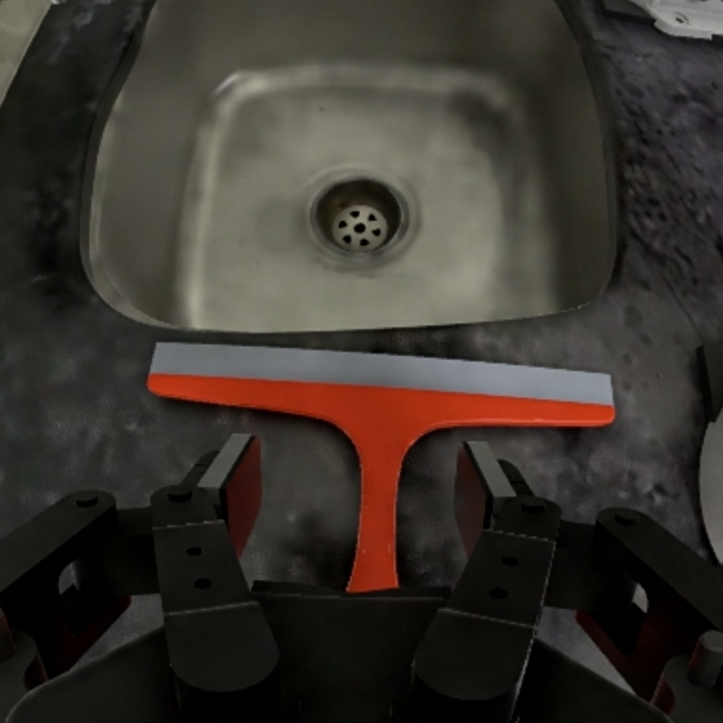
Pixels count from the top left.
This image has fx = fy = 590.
[request] Is it the point at (448, 65) or the orange squeegee at (444, 394) that's closer to the camera?
[reply] The orange squeegee at (444, 394).
[request] Give me the depth of the point at (638, 271). In inches, please.
[reply] 12.6 in.
[request] Straight-line distance, the point at (427, 429) to the orange squeegee at (444, 394)? In inches, please.
[reply] 0.8 in.
[request] Does the point at (427, 429) fall at a range of less than 6 in from the camera? (yes/no)
[reply] No.
[request] For this image, determine the depth of the point at (309, 567). In inches, please.
[reply] 10.5 in.
[request] From the camera's point of view, which is nearer: the point at (630, 99) or the point at (489, 550)?
[reply] The point at (489, 550).
[request] Depth of the point at (71, 400) from the viewer? In inches, please.
[reply] 11.5 in.
